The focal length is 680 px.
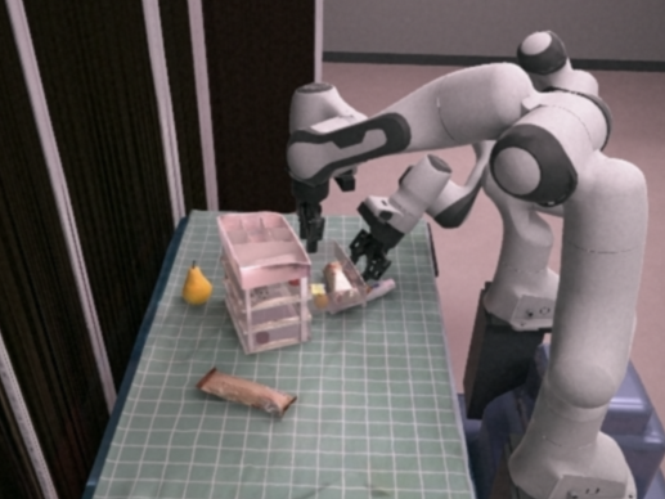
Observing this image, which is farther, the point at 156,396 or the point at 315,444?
the point at 156,396

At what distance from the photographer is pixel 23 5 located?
4.218 feet

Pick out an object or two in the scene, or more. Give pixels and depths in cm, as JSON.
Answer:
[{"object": "yellow pear", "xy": [191, 291], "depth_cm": 161.9}, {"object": "drawer organizer", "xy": [255, 260], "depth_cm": 148.9}, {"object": "brown snack packet", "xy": [225, 390], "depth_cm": 136.4}]

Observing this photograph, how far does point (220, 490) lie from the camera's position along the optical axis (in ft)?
3.99

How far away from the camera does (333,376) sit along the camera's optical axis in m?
1.46

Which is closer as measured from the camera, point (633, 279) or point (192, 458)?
point (633, 279)

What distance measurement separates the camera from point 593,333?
97.7cm

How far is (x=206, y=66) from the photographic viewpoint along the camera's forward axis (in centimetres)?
235.5

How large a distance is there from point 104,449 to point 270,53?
5.452 feet

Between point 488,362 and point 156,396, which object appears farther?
point 488,362

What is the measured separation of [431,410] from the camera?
1.39 meters

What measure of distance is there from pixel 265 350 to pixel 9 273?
0.58m

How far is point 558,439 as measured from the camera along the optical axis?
113.6 cm

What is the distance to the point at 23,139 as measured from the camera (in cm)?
128.3

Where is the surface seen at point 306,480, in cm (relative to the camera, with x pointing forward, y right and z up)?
(124.0, -4.8, -42.7)

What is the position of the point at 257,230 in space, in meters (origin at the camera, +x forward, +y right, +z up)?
(1.588, -0.175, 0.044)

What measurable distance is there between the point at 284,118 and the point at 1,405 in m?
1.82

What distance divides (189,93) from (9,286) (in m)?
1.25
